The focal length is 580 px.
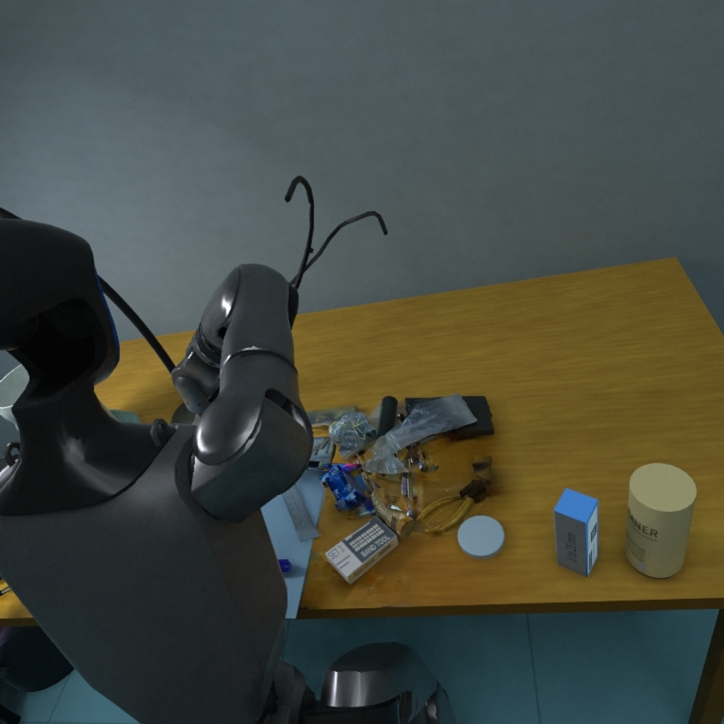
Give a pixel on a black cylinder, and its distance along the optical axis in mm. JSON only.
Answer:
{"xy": [384, 419], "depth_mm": 870}

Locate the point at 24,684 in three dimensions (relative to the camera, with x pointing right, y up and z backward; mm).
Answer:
(-876, -840, -1518)

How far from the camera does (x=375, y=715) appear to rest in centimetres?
65.8

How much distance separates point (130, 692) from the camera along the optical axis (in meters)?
0.534

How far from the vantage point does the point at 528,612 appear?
653 mm

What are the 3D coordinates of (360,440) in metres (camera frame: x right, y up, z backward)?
(-0.002, -0.117, -0.869)

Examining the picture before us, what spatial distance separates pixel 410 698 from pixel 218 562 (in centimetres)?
44.6

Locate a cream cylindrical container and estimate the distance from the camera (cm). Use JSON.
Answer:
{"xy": [653, 540], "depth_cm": 58.0}

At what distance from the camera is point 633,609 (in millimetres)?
627

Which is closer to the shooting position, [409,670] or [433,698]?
[409,670]

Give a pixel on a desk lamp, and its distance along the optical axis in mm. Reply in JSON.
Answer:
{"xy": [114, 298], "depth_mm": 848}

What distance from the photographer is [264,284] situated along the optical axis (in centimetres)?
55.8

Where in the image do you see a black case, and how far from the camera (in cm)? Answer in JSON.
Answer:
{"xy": [481, 415], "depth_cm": 84.5}

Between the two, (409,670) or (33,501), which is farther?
(409,670)

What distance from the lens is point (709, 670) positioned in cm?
92.9

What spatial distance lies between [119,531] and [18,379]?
662 mm

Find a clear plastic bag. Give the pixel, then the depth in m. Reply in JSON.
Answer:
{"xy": [351, 433], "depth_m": 0.877}

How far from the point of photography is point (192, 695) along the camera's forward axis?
1.704 feet

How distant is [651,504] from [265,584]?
370 millimetres

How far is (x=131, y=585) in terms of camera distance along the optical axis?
0.448 m

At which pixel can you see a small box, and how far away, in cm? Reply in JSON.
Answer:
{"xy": [362, 551], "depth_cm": 71.6}

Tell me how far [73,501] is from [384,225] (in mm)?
454

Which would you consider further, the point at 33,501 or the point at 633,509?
the point at 633,509
